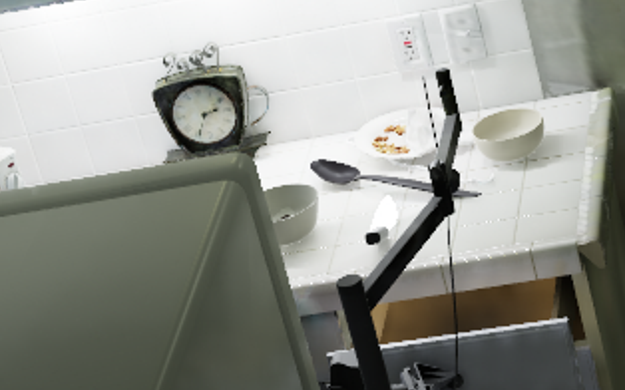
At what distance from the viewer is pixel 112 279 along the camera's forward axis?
8.674 ft

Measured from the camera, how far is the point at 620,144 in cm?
490.2

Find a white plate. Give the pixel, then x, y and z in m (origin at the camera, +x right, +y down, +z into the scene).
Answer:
[383, 132], at (0.134, -0.119, 4.887)

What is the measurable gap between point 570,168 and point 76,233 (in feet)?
6.419

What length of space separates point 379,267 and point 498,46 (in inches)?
44.42

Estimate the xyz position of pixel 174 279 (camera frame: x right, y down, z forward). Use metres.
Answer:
(-0.140, 0.086, 2.608)

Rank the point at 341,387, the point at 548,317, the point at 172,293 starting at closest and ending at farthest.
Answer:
1. the point at 172,293
2. the point at 341,387
3. the point at 548,317

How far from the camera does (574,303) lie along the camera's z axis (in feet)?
14.772

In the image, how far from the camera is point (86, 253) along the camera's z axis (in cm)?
271.6

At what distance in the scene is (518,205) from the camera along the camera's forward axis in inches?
177.31

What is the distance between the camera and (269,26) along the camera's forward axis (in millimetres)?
4893

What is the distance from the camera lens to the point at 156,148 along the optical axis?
16.559 feet

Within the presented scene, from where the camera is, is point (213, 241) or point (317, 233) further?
point (317, 233)

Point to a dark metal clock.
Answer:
[221, 112]

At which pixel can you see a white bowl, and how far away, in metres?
(522,128), 4.743 metres

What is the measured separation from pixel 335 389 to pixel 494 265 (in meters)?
0.379

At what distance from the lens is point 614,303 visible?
465.9 centimetres

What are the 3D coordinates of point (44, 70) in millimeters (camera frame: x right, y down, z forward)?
(-520, -241, 5004)

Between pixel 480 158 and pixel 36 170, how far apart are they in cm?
94.1

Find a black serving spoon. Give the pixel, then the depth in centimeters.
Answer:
[347,172], 478.2 centimeters

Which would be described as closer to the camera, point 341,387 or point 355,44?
point 341,387
